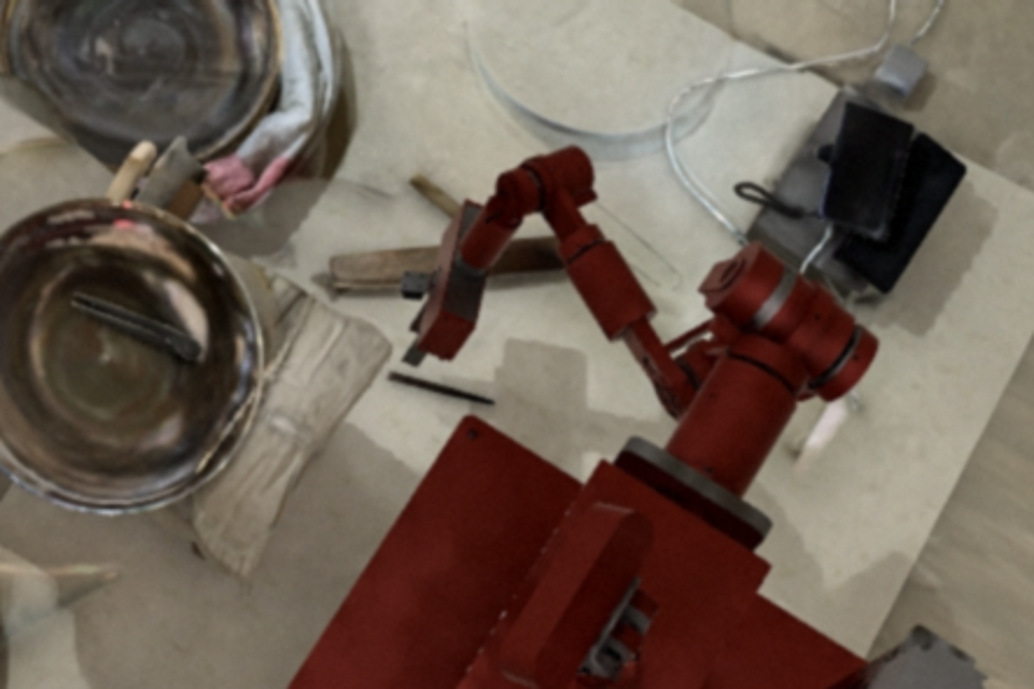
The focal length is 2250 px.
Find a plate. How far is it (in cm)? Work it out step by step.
Location: (50, 360)
Edges: (105, 199), (105, 513)
Size in the image = 513 - 199 = 314 px
True size ~ 32.3 cm
Distance = focal length * true size / size in the image = 2250 * 32.3 / 314 = 231.4 cm
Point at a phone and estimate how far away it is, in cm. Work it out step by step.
Location: (874, 136)
Edges: (850, 231), (880, 112)
Size in the image = sqrt((880 - 850)**2 + (231 - 112)**2) = 123 px
True size ~ 14.9 cm
Distance = focal length * true size / size in the image = 2250 * 14.9 / 123 = 272.6 cm
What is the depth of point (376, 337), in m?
2.399
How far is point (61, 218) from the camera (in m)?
2.297
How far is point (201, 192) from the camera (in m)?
2.394
